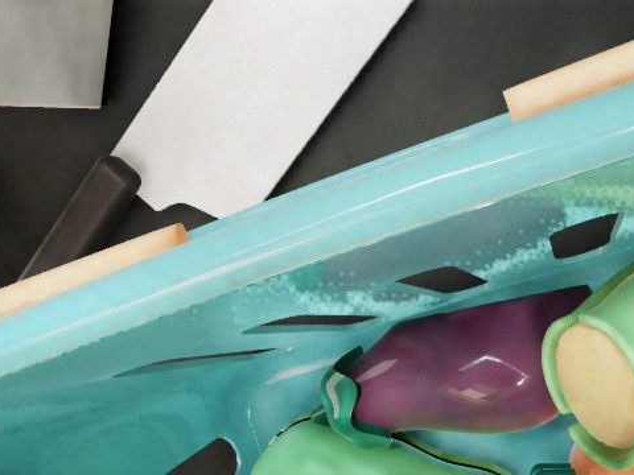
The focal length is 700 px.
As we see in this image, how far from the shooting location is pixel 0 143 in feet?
0.818

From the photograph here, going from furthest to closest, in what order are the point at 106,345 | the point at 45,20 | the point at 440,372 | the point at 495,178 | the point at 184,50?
the point at 184,50
the point at 45,20
the point at 440,372
the point at 106,345
the point at 495,178

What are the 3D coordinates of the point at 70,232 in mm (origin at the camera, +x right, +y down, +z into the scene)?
(-79, -1, 230)

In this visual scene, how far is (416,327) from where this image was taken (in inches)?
7.04

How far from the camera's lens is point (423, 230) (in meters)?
0.084

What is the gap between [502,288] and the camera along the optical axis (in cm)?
19.8

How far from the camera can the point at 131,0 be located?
23.0cm

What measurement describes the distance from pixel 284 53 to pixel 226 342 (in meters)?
0.100

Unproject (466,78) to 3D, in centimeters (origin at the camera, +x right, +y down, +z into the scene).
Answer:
(4.3, -4.6, 20.2)

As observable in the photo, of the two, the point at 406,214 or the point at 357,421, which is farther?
the point at 357,421

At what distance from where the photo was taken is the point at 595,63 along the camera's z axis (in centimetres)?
8.0

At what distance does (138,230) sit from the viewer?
238 millimetres

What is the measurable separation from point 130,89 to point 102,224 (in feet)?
0.149

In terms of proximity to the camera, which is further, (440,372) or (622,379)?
(440,372)

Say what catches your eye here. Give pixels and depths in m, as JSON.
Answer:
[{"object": "green toy vegetable", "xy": [474, 465], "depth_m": 0.200}, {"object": "purple toy eggplant", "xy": [408, 380], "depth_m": 0.176}]

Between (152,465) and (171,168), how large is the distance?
3.54 inches

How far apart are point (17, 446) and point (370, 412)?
8.5 cm

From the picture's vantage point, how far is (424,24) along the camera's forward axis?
204 millimetres
